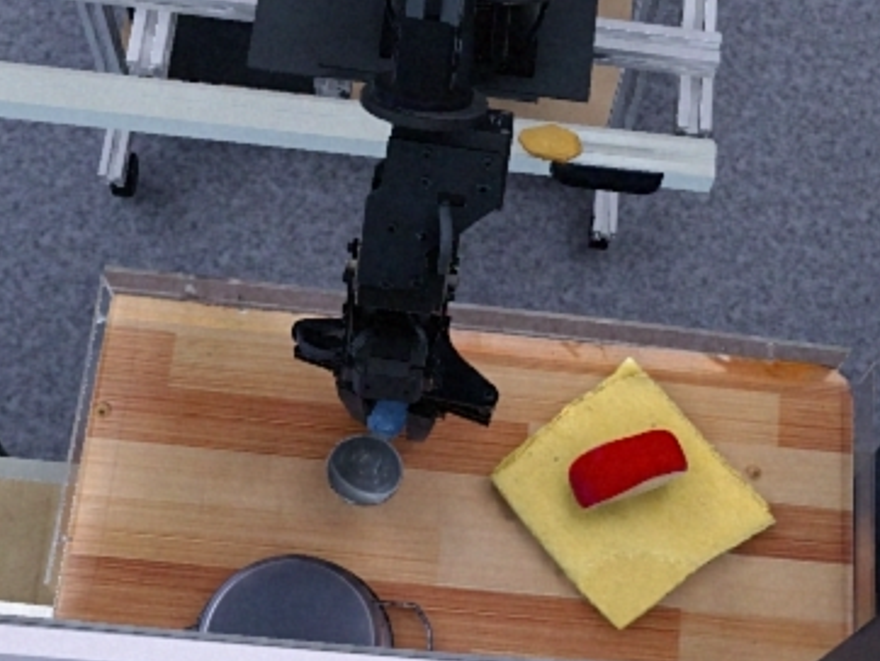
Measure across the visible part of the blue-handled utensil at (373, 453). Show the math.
Physical size ≈ 3.4 cm
Edge pixels: (330, 451), (400, 455)
Size in pixels = √((400 − 330)² + (455 − 451)²) = 70 px
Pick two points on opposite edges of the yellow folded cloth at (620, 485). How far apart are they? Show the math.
Physical size ≈ 10.7 cm
Edge pixels: (560, 413), (692, 570)
Size in pixels = √((692 − 560)² + (570 − 413)²) = 205 px
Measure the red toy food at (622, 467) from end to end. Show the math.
Physical size ≈ 6.0 cm
Edge pixels: (571, 485), (682, 448)
Size in pixels = √((682 − 571)² + (485 − 448)²) = 117 px
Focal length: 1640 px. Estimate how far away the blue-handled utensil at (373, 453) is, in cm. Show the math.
Depth = focal length × physical size ÷ size in pixels = 1640 × 3.4 ÷ 70 = 79.7 cm
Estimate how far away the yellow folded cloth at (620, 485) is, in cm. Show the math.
Depth = focal length × physical size ÷ size in pixels = 1640 × 10.7 ÷ 205 = 85.6 cm
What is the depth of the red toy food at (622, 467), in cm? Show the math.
Depth = focal length × physical size ÷ size in pixels = 1640 × 6.0 ÷ 117 = 84.1 cm
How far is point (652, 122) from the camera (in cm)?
162.5
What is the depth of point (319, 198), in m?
1.548
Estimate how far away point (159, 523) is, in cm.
82.1
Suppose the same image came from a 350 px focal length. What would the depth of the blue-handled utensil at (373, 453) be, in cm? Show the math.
Depth = focal length × physical size ÷ size in pixels = 350 × 3.4 ÷ 70 = 17.0 cm
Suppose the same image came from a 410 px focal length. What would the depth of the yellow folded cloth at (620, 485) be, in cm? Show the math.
Depth = focal length × physical size ÷ size in pixels = 410 × 10.7 ÷ 205 = 21.4 cm
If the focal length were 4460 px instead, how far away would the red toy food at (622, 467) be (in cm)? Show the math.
Depth = focal length × physical size ÷ size in pixels = 4460 × 6.0 ÷ 117 = 228.7 cm
